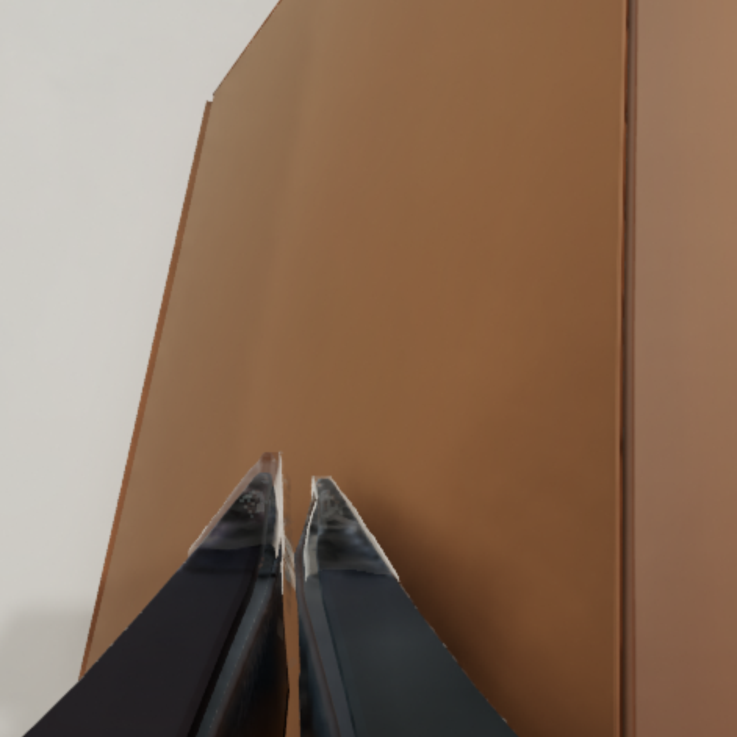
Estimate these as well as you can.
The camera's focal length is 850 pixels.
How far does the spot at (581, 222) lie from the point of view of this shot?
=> Approximately 9.2 centimetres.
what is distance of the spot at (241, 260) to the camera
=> Approximately 19.9 centimetres.
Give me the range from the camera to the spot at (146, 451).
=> Approximately 22.7 centimetres.
